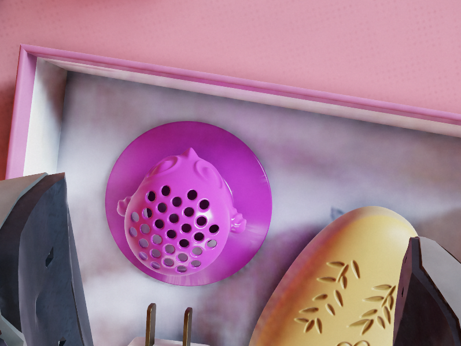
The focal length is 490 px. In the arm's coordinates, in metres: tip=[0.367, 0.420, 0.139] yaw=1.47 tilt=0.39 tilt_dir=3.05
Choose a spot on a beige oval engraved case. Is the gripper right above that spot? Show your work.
Beige oval engraved case: at (353, 320)
Spot straight below the gripper: (243, 204)
Error right in the picture ≈ 0.033 m
Error up in the picture ≈ -0.033 m
Picture right, in the arm's axes = (cos(yaw), sin(yaw)) = (cos(1.47), sin(1.47)) = (0.101, 0.995)
Picture up, in the arm's axes = (-sin(yaw), cos(yaw)) = (-0.995, 0.101)
Move = error right × picture right + error up × picture up = 0.033 × (0.101, 0.995) + (-0.033) × (-0.995, 0.101) = (0.036, 0.030) m
New position = tip + move = (0.367, 0.420) + (0.036, 0.030) = (0.403, 0.450) m
Distance to move = √(0.036² + 0.030²) = 0.047 m
Lined up (within 0.02 m)? 0.047 ≥ 0.02, so no
